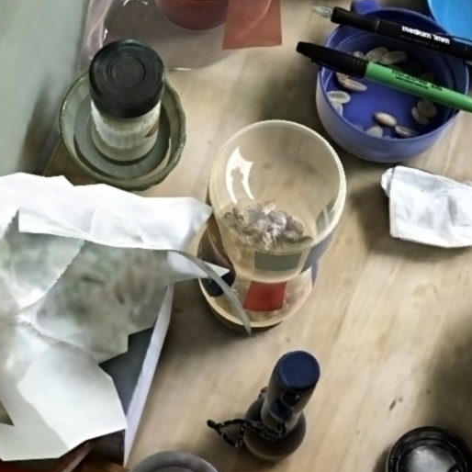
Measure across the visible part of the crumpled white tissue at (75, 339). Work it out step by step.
True size ≈ 16.4 cm
Edges: (56, 458), (101, 183)
Size in the image = √((101 - 56)² + (458 - 183)²) = 279 px
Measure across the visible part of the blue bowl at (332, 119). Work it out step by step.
True size ≈ 9.0 cm
Edges: (316, 102), (435, 142)
Size in the image = √((435 - 316)² + (142 - 102)²) = 126 px
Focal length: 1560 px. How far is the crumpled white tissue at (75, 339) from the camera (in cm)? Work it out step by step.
Distance from the camera = focal length · true size / size in the image = 1560 · 16.4 / 279 = 91.7 cm
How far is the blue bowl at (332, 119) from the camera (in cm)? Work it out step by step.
Distance from the camera = focal length · true size / size in the image = 1560 · 9.0 / 126 = 111.4 cm
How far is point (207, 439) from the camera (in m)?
1.06
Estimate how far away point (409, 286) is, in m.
1.10
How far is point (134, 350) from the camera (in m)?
0.94
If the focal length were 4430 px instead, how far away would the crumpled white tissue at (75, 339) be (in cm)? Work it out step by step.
Distance from the camera = focal length · true size / size in the image = 4430 · 16.4 / 279 = 260.4 cm
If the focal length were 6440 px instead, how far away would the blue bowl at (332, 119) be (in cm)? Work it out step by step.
Distance from the camera = focal length · true size / size in the image = 6440 · 9.0 / 126 = 460.0 cm
